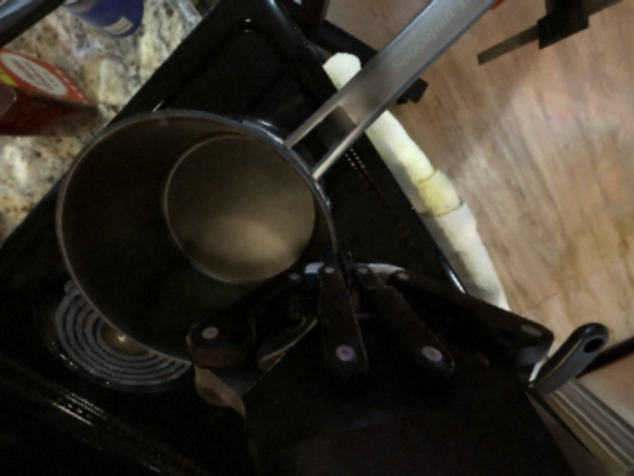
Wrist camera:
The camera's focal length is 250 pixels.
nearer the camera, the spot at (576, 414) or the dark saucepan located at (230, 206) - the dark saucepan located at (230, 206)
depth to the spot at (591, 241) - 147.6 centimeters
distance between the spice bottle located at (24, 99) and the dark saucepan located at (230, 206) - 18.6 centimeters
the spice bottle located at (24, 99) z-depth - 18.7 centimeters
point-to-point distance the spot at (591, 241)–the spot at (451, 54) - 126.7 centimeters
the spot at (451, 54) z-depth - 105.8 centimeters
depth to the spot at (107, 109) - 26.9 centimeters
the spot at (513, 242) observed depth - 142.5 centimeters
